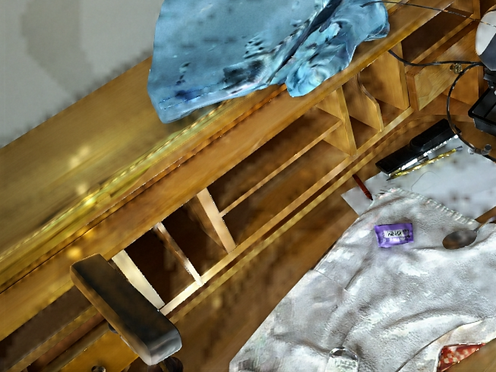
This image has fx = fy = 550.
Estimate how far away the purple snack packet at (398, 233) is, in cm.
99.6
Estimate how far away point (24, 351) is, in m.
0.733
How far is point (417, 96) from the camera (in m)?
0.999
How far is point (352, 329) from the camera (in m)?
0.898
